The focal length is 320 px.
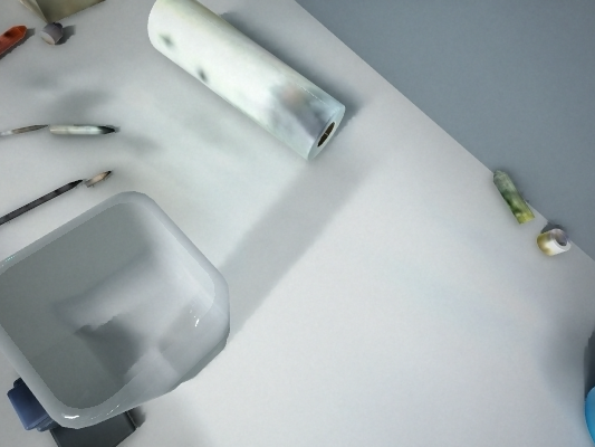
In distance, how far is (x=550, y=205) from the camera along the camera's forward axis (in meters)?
0.55

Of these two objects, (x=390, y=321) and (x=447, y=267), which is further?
(x=447, y=267)

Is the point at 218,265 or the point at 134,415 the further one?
the point at 218,265

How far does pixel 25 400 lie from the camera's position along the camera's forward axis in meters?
0.29

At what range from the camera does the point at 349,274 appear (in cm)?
45.9

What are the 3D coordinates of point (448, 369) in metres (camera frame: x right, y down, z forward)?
(0.207, 0.200, 0.430)

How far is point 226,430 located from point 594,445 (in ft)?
1.64

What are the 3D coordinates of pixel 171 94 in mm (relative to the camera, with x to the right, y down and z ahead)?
(-203, -209, 526)

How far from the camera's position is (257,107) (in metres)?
0.47

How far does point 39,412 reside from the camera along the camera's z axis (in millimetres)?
287

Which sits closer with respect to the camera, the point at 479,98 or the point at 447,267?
the point at 447,267

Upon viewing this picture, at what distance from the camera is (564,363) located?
46.5 centimetres

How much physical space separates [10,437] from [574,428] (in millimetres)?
678

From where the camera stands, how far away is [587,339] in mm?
489

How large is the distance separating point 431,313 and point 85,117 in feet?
1.91

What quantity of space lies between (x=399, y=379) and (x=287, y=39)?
24.67 inches

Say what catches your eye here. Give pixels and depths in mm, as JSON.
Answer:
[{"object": "milky tub", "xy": [68, 333], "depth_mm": 181}, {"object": "black pen", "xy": [8, 218], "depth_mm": 399}, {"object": "paper roll", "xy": [231, 53], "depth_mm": 459}, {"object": "reddish-brown cylinder", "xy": [19, 30], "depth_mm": 504}, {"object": "green cylinder", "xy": [505, 189], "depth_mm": 559}]

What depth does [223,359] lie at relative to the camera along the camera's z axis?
15.19 inches
